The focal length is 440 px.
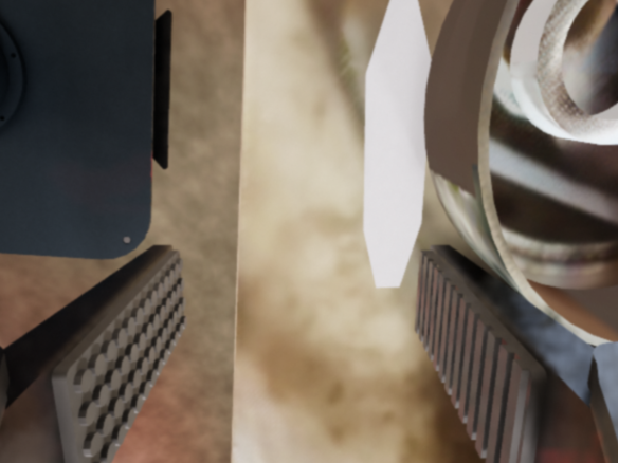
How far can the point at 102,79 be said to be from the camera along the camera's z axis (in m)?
0.62

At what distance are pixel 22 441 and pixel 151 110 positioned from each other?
64.7 centimetres

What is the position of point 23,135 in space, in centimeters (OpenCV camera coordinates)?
(-41.1, -13.8, 62.4)

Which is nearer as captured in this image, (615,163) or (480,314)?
(480,314)

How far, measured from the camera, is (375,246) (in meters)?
0.14

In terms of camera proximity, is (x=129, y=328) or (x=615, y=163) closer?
(x=129, y=328)

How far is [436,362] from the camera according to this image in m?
0.10

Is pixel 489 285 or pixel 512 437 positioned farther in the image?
pixel 489 285

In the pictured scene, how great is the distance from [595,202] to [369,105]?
0.258 ft

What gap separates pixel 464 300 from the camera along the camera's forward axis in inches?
3.12

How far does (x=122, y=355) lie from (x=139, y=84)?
2.073 ft

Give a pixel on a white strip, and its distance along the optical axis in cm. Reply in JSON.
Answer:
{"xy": [391, 155], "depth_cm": 13.5}

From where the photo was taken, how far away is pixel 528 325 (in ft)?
0.22

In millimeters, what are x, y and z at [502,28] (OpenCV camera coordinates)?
(39, -41, 87)

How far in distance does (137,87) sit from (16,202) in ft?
0.83

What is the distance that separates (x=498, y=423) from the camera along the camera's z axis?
6.5cm

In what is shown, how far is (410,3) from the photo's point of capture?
12.4 centimetres

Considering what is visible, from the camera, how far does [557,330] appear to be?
0.219 ft

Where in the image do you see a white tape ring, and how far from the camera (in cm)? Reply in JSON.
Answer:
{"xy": [544, 108], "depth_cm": 10.7}
